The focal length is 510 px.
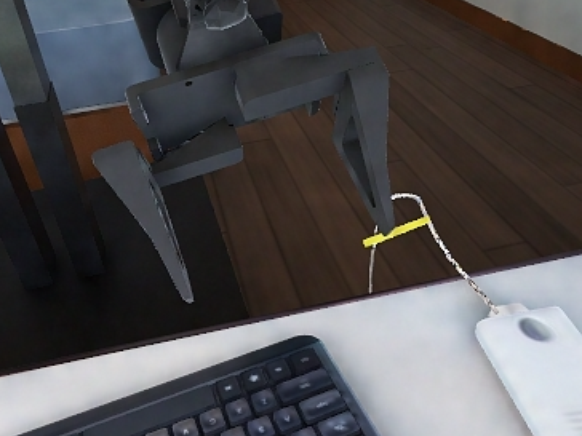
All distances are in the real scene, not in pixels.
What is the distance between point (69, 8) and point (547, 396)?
1.417 metres

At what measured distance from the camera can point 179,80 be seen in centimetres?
23.9

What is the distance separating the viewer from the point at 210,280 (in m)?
0.919

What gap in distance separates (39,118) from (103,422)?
1.741 feet

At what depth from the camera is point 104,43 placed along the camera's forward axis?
1260 mm

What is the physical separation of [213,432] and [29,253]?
0.657 metres

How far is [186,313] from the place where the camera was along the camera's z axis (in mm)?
859

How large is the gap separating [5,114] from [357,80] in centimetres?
133.1

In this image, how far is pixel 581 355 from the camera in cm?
38.2

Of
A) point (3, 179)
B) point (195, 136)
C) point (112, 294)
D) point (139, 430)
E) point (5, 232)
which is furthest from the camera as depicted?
point (112, 294)

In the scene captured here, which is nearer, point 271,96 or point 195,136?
point 271,96

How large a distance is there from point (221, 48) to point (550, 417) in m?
0.306

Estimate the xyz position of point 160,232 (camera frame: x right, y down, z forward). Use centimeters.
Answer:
(-6.0, 0.6, 23.1)

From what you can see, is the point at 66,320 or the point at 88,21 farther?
the point at 88,21

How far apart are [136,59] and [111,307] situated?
2.391 ft

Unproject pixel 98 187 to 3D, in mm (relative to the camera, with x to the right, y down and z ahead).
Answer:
(-449, -71, 1159)

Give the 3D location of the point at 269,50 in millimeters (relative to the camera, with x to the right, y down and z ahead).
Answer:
(-11, -82, 246)

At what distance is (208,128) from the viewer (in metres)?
0.284

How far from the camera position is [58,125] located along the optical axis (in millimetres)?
760

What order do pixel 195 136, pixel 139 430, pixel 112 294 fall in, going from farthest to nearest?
pixel 112 294 → pixel 139 430 → pixel 195 136

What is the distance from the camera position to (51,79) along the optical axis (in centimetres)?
127.4

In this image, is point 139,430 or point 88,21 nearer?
point 139,430

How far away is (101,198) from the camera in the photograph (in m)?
1.124
